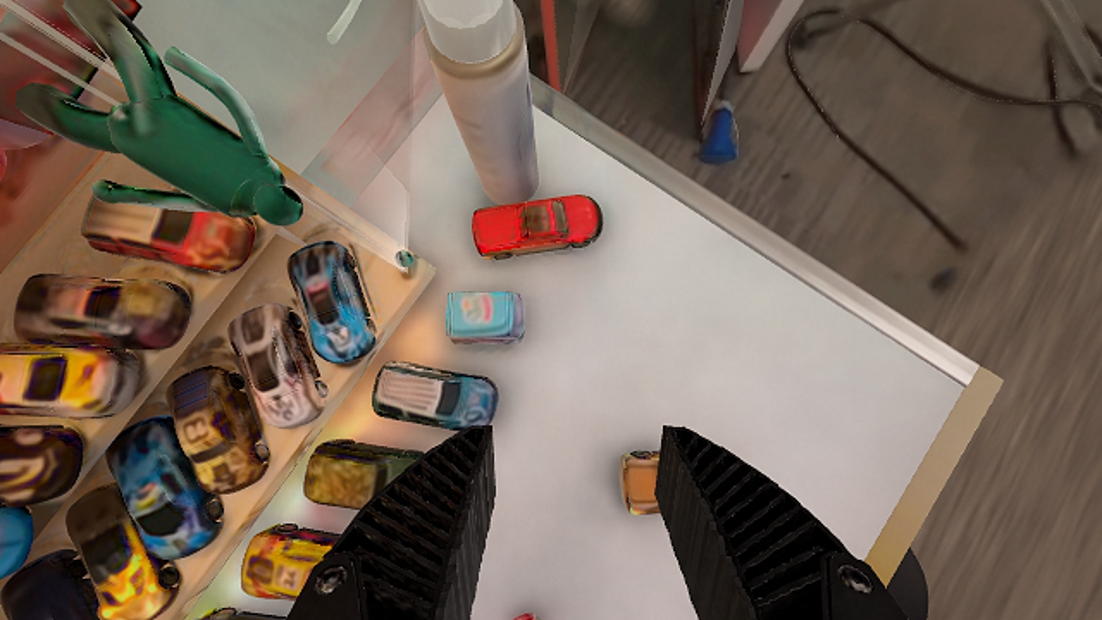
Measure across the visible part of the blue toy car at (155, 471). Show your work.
Actual size ≈ 7.0 cm
Edge pixels: (132, 425), (196, 552)
Size in pixels = √((196 - 132)² + (552 - 425)²) = 142 px
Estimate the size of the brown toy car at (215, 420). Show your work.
Actual size ≈ 6.4 cm
Edge pixels: (196, 368), (240, 490)
Size in pixels = √((240 - 196)² + (490 - 368)²) = 130 px
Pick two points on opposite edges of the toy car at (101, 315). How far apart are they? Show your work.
Actual size ≈ 2.9 cm
Edge pixels: (100, 346), (103, 277)
Size in pixels = √((103 - 100)² + (346 - 277)²) = 69 px
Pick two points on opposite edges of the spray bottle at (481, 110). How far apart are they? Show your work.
Actual size ≈ 3.2 cm
Edge pixels: (453, 117), (531, 99)
Size in pixels = √((531 - 453)² + (117 - 99)²) = 80 px
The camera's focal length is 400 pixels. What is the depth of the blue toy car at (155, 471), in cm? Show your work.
Distance from the camera = focal length × actual size / size in pixels = 400 × 7.0 / 142 = 19.7 cm
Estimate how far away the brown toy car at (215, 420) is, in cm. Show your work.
Distance from the camera = focal length × actual size / size in pixels = 400 × 6.4 / 130 = 19.7 cm
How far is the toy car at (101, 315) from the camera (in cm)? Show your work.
Distance from the camera = focal length × actual size / size in pixels = 400 × 2.9 / 69 = 16.8 cm
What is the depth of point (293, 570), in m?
0.195
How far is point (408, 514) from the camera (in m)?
0.087
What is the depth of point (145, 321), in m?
0.167
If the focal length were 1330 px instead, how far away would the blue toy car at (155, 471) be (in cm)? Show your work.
Distance from the camera = focal length × actual size / size in pixels = 1330 × 7.0 / 142 = 65.6 cm
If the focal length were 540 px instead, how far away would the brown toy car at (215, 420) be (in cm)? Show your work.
Distance from the camera = focal length × actual size / size in pixels = 540 × 6.4 / 130 = 26.6 cm
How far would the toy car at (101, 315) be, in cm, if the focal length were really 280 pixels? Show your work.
Distance from the camera = focal length × actual size / size in pixels = 280 × 2.9 / 69 = 11.8 cm
